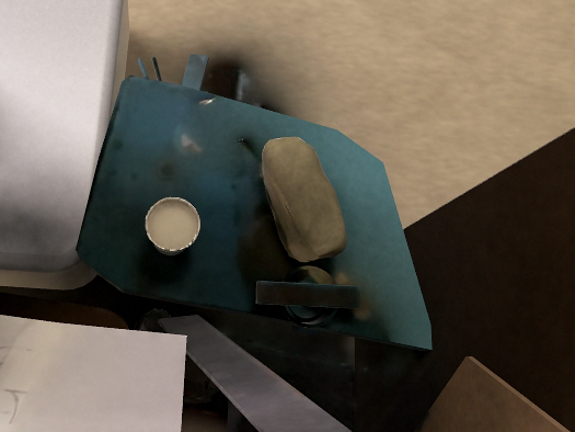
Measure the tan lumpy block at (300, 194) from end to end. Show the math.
Physical size ≈ 15.1 cm
Opposite edges: (283, 137), (320, 258)
Size in the image = √((320 - 283)² + (258 - 137)²) = 127 px
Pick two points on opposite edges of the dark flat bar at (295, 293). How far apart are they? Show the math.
Physical size ≈ 12.3 cm
Opposite edges: (256, 292), (360, 297)
Size in the image = √((360 - 256)² + (297 - 292)²) = 104 px
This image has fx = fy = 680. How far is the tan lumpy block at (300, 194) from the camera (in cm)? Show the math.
Distance = focal length · physical size / size in the image = 680 · 15.1 / 127 = 80.9 cm
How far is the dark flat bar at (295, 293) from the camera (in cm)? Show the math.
Distance = focal length · physical size / size in the image = 680 · 12.3 / 104 = 80.4 cm
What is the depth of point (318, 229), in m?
0.780
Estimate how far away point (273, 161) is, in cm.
79.6
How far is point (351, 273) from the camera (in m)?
0.840
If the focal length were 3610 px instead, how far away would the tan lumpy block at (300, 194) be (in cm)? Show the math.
Distance = focal length · physical size / size in the image = 3610 · 15.1 / 127 = 429.2 cm
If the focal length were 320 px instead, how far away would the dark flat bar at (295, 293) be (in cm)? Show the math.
Distance = focal length · physical size / size in the image = 320 · 12.3 / 104 = 37.8 cm
